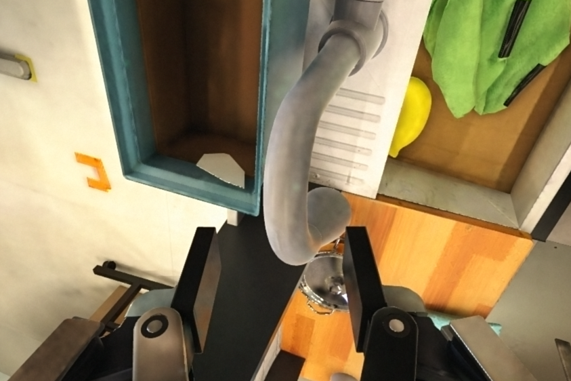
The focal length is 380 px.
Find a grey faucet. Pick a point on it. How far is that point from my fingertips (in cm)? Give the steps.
Where the fingertips would meet: at (282, 243), depth ~ 14.5 cm
Grey faucet: at (284, 190), depth ~ 15.9 cm
Ahead = object depth - fingertip depth = 15.9 - 14.5 = 1.4 cm
Right of the fingertips ~ 0.0 cm
Down from the fingertips ~ -2.0 cm
Straight-line distance = sqrt(ahead**2 + right**2 + down**2) = sqrt(1.4**2 + 0.0**2 + (-2.0)**2) = 2.4 cm
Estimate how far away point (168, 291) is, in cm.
11.4
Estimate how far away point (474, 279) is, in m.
0.423
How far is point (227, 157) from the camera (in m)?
0.267
